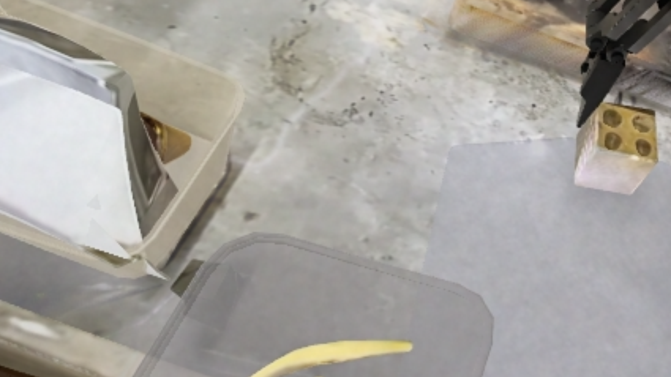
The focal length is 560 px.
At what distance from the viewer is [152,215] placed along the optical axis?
0.945 feet

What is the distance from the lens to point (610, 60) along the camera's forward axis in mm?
252

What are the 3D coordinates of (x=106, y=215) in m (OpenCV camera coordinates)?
(-0.086, 0.012, 0.249)

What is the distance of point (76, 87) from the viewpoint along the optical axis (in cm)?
24.4

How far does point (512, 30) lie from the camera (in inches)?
14.48

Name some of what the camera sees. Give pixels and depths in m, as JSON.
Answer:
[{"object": "pale grey sheet", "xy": [644, 254], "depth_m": 0.301}, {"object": "brass dapping block", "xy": [627, 138], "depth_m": 0.302}]

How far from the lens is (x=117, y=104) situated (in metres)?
0.241

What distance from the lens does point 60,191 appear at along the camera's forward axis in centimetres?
23.7

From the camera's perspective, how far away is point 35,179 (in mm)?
235

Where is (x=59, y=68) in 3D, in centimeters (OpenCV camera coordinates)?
(-9.9, -4.5, 24.2)

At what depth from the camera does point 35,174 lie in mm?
235

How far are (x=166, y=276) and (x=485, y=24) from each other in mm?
253

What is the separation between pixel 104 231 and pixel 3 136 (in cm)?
4.7
